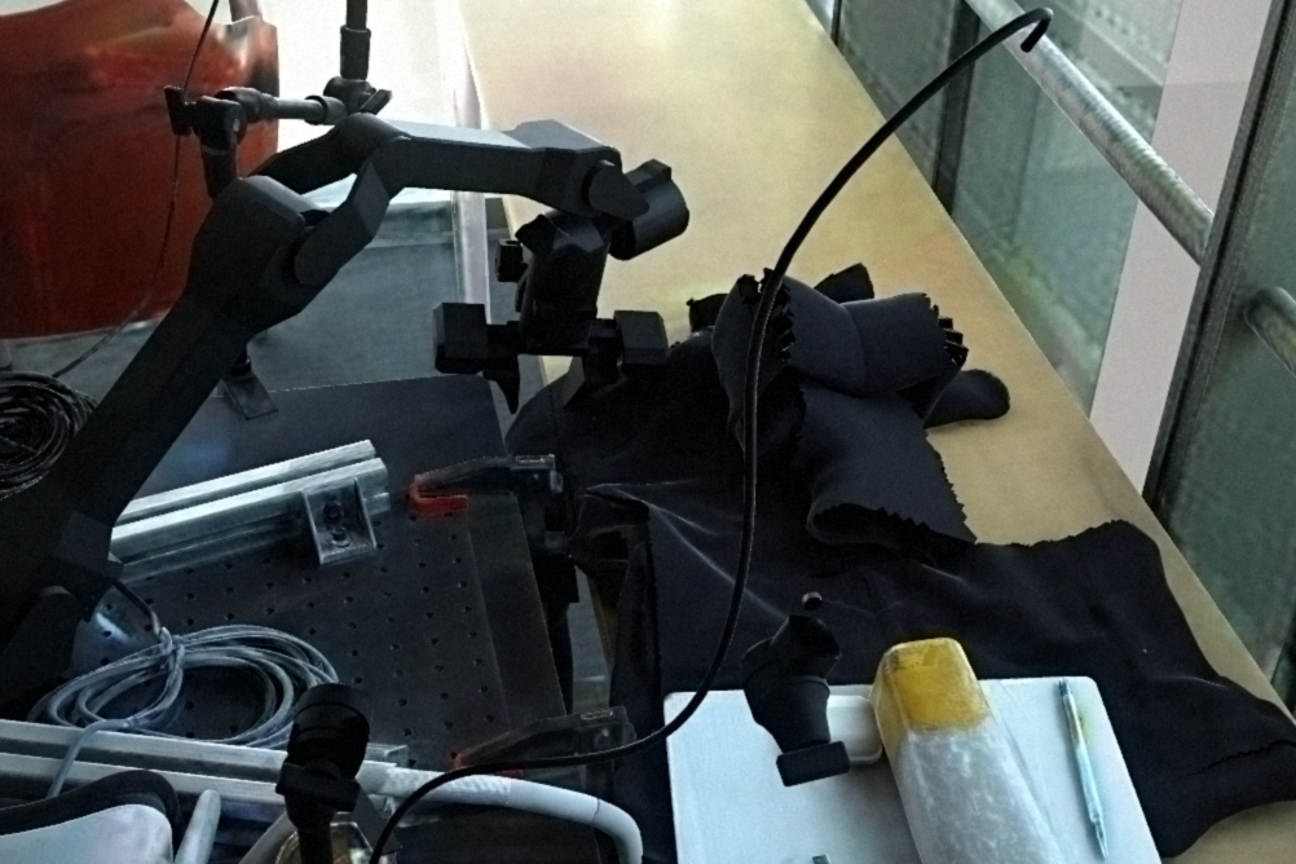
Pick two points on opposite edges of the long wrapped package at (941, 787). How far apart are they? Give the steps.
Real size ≈ 7.5 cm
Opposite edges: (903, 805), (1013, 756)
Size in the image = √((1013 − 903)² + (805 − 756)²) = 120 px
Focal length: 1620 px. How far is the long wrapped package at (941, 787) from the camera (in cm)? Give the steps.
Depth = focal length × real size / size in the image = 1620 × 7.5 / 120 = 101.2 cm
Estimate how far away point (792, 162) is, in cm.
178.3
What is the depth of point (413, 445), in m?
1.258
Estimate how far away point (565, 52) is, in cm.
198.2
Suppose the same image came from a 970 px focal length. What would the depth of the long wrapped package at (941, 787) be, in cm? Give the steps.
Depth = focal length × real size / size in the image = 970 × 7.5 / 120 = 60.6 cm
